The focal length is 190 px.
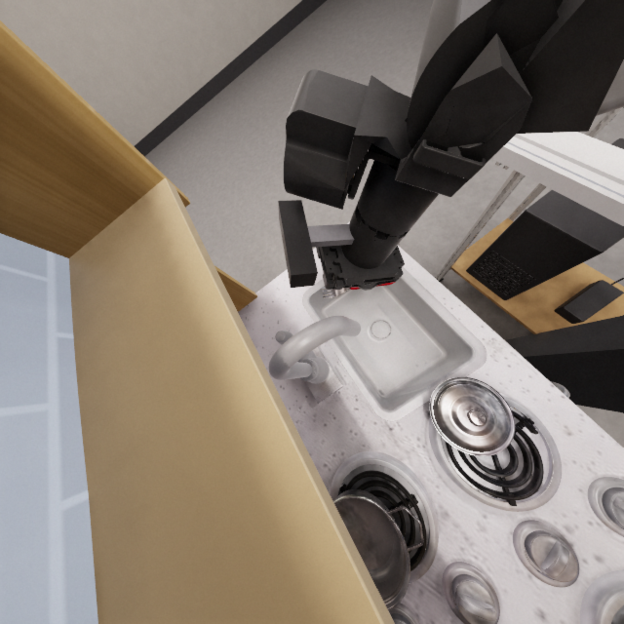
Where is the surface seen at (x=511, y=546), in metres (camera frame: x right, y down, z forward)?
(0.228, 0.268, 0.220)

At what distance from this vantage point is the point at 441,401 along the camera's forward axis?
254 millimetres

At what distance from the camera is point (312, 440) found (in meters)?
0.31

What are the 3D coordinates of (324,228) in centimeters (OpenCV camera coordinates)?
(1.3, -8.6, 19.8)

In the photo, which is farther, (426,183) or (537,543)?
(537,543)

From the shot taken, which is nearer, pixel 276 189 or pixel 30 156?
pixel 30 156

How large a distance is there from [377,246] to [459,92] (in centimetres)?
11.6

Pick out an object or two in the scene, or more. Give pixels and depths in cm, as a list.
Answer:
- stove knob (477, 596): 21.0 cm
- silver pot lid (455, 410): 24.5 cm
- tap spout (278, 363): 15.5 cm

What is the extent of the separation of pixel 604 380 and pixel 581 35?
62.9 cm

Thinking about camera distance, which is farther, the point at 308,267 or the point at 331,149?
the point at 308,267

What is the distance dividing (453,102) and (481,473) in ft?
1.14

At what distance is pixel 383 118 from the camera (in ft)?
0.38

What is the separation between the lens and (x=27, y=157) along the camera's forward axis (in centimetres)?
13.6

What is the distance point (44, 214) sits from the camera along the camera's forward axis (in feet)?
0.53

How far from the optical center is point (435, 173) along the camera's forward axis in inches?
4.11

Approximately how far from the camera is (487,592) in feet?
0.69

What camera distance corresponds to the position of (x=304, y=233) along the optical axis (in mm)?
192

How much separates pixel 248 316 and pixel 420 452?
1.200ft
